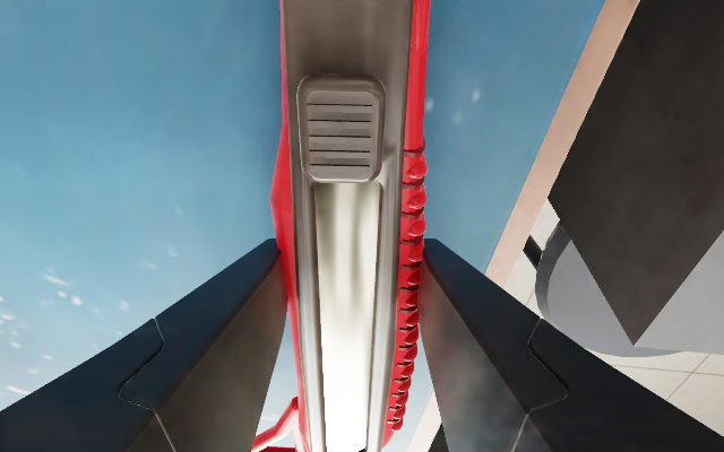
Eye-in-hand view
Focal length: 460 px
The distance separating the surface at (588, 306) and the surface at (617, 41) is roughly 52.3 centimeters.
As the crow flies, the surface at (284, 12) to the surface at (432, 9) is 4.2 centimeters.
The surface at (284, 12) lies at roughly 6.0 centimeters from the camera.
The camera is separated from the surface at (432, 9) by 9.2 centimeters.
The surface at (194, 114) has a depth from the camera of 10.5 centimeters.
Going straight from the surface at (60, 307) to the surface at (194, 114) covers 8.4 centimeters.
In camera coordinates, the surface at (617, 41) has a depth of 9.7 centimeters.
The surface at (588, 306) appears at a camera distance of 55.2 centimeters.
